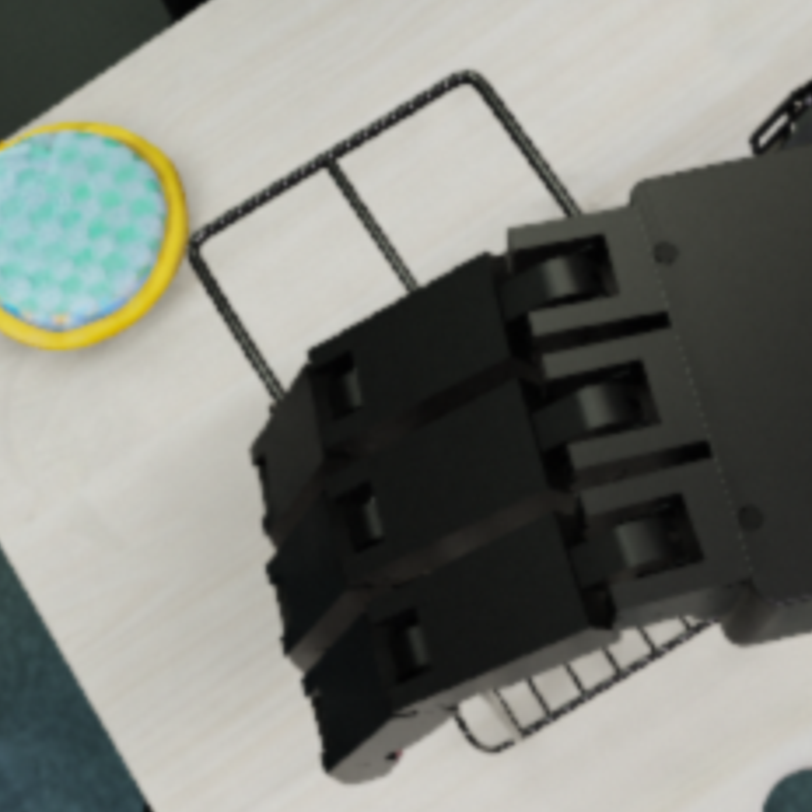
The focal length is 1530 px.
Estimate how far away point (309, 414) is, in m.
0.402
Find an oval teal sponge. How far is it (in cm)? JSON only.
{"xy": [78, 222], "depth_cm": 76.4}
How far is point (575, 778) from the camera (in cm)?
69.0
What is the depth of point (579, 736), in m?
0.694
